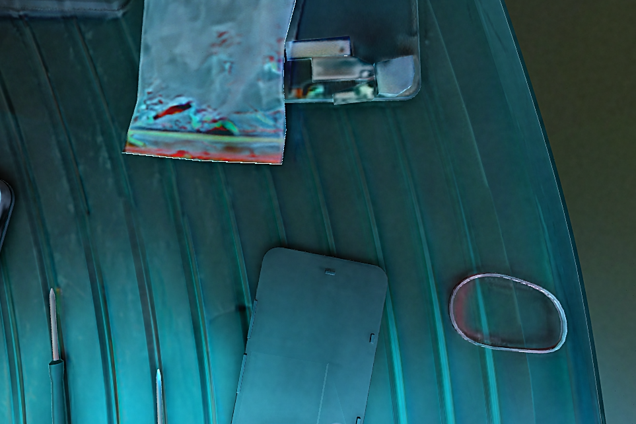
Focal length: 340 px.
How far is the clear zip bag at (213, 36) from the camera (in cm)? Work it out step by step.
True size ≈ 6.5 cm
Edges: (142, 29), (284, 43)
Apparent size = √((284 - 142)² + (43 - 29)²) = 143 px
Distance = focal length × true size / apparent size = 340 × 6.5 / 143 = 15.5 cm
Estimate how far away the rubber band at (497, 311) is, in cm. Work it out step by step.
True size ≈ 4.9 cm
Edges: (447, 305), (565, 319)
Apparent size = √((565 - 447)² + (319 - 305)²) = 119 px
Distance = focal length × true size / apparent size = 340 × 4.9 / 119 = 14.0 cm
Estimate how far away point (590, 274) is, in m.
0.152
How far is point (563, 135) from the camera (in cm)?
15.5
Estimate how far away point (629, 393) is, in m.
0.150
